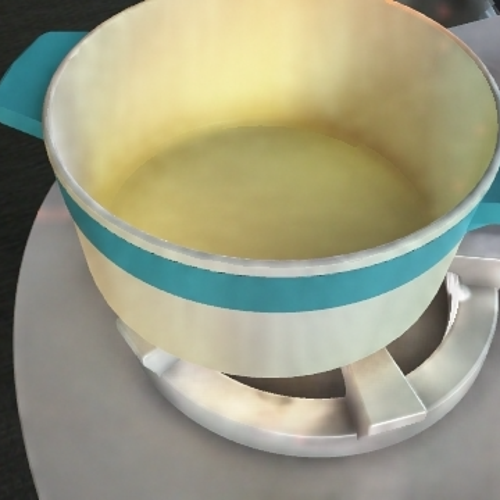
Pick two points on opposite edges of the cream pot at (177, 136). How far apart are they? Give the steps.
Real span ≈ 12.9 cm
Edge pixels: (89, 265), (461, 40)
Span in pixels = √((461 − 89)² + (265 − 40)²) = 435 px
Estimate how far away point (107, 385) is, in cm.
24.1
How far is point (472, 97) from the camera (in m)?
0.21
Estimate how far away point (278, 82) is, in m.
0.27
